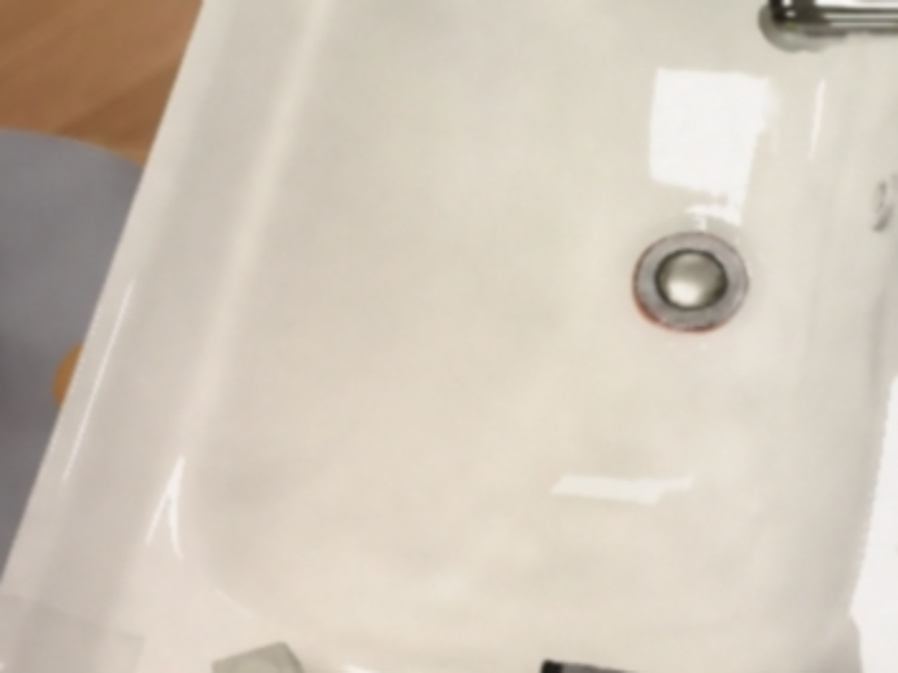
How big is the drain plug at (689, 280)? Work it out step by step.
True size ~ 3.4 cm
Edges: (660, 280), (723, 280)
Size in pixels = 723 - 660 = 63 px
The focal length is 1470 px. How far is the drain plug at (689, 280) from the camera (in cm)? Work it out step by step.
Distance = focal length * true size / size in pixels = 1470 * 3.4 / 63 = 79.3 cm
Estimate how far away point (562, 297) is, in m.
0.821
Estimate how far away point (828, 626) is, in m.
0.610
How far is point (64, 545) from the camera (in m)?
0.645
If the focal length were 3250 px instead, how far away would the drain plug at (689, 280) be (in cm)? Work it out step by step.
Distance = focal length * true size / size in pixels = 3250 * 3.4 / 63 = 175.4 cm
